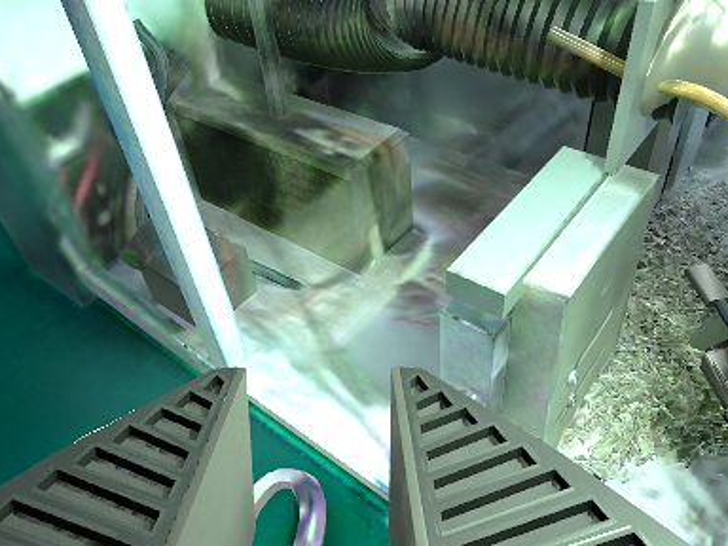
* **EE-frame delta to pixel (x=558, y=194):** right 6.3 cm; up 1.8 cm; forward 10.2 cm
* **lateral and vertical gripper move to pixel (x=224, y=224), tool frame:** left 6.4 cm; down 2.5 cm
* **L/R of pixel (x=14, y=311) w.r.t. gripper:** left
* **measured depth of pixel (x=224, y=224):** 33.1 cm
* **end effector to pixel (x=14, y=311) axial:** 21.7 cm
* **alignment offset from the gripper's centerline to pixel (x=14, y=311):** left 16.7 cm; down 6.4 cm
